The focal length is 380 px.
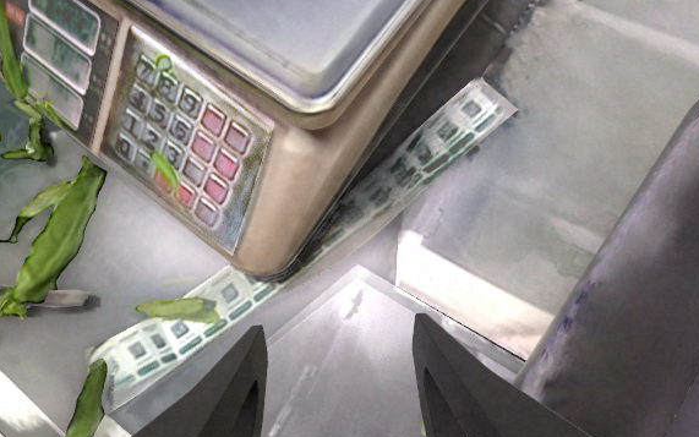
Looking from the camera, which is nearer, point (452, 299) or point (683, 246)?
point (683, 246)

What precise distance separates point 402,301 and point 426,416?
0.589 feet

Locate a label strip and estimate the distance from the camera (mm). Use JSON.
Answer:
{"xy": [332, 240], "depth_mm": 285}

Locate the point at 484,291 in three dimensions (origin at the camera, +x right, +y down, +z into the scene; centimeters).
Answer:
(9.4, 5.2, 26.4)

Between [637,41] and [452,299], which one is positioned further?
[637,41]

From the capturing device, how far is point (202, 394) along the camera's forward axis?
71 millimetres

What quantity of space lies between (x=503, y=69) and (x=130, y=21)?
10.59 inches

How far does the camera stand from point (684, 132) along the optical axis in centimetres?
21.6

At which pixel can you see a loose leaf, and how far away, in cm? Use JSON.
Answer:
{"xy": [23, 152], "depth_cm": 32.3}

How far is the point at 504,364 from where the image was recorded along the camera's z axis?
0.839 feet

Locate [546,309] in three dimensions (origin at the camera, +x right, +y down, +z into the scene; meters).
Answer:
(0.134, 0.063, 0.257)

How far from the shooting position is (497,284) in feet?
0.87

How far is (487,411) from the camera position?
0.197 ft

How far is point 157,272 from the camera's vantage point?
0.30 meters

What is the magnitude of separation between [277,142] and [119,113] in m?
0.13

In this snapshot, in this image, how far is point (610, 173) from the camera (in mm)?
277

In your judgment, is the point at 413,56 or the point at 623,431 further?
the point at 413,56

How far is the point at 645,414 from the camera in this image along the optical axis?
0.441 ft

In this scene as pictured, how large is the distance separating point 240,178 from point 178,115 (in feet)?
0.20
